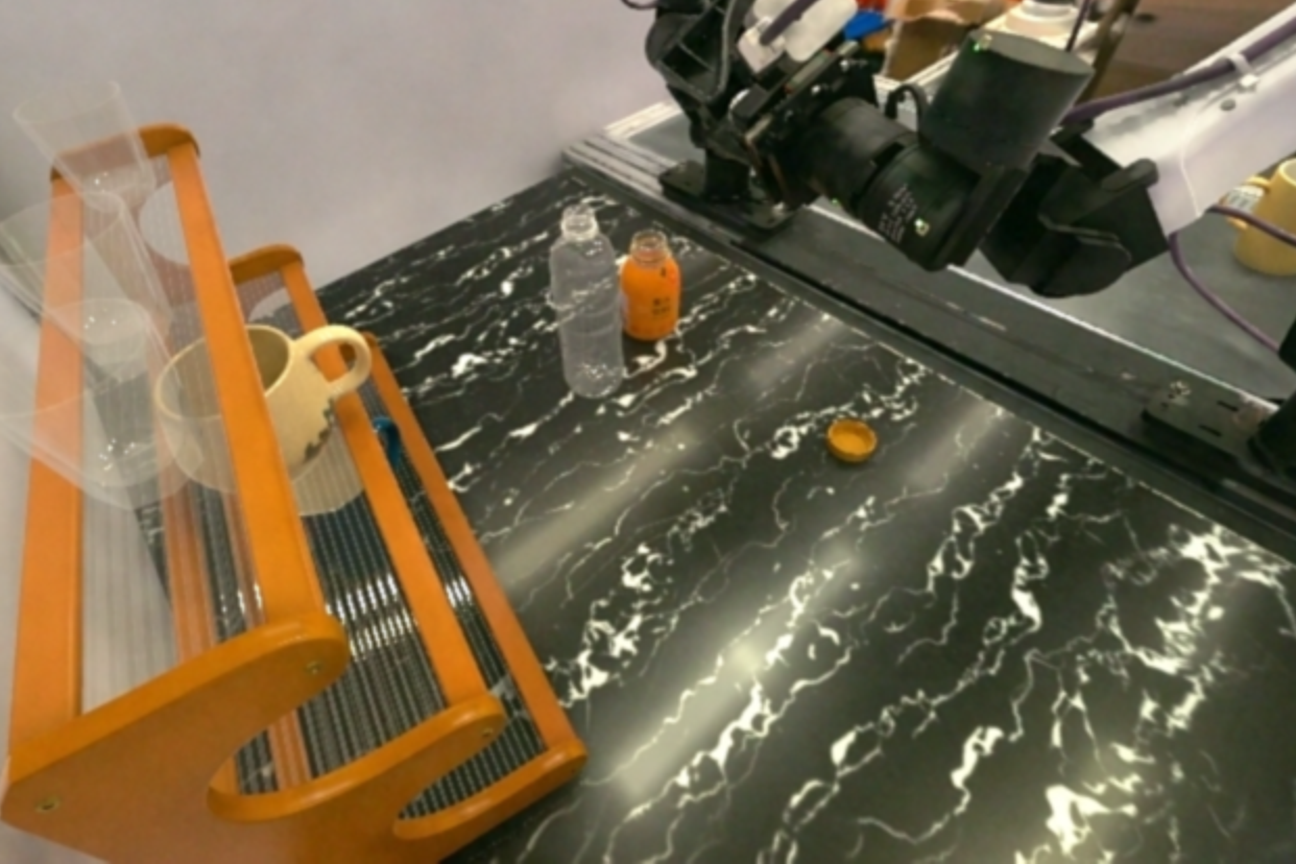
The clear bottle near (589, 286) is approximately 2.5 inches in width.
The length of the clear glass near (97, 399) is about 3.4 inches.
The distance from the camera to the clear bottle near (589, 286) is 23.8 inches.
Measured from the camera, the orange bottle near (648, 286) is 28.0 inches away.
